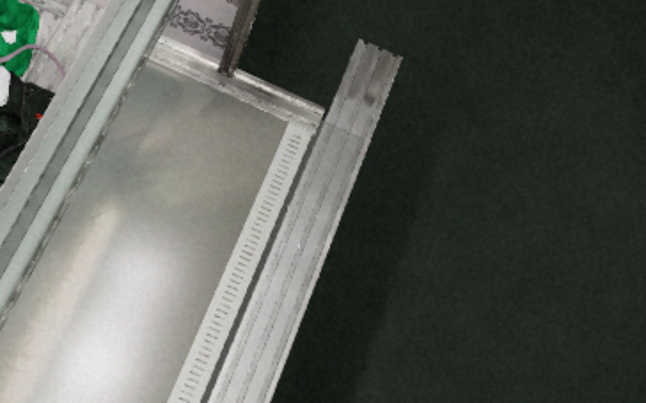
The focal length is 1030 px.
Using depth, how far is the spot at (x=403, y=162) from the spot at (x=416, y=331)? No need to be exact.
Answer:
approximately 47 centimeters
Which is further off, the spot at (x=222, y=13) or the spot at (x=318, y=283)?
Answer:
the spot at (x=318, y=283)
How far does the camera sit from the spot at (x=416, y=331)? No need to be exact.
Answer:
approximately 261 centimeters
is the spot at (x=309, y=89) closer than 600 centimeters to the camera
Answer:
yes
Quick check: how far is the spot at (x=318, y=283) from the spot at (x=222, y=13)? No need to be exact.
Answer:
approximately 101 centimeters
How much distance separates the camera from the spot at (x=430, y=274)? No need to be exact.
Answer:
approximately 268 centimeters
Distance from camera to the spot at (x=316, y=361): does it exceed 600 centimeters?
Answer:
no
Given 100 centimeters, is the spot at (x=403, y=162) nearer the camera than that?
Answer:
no
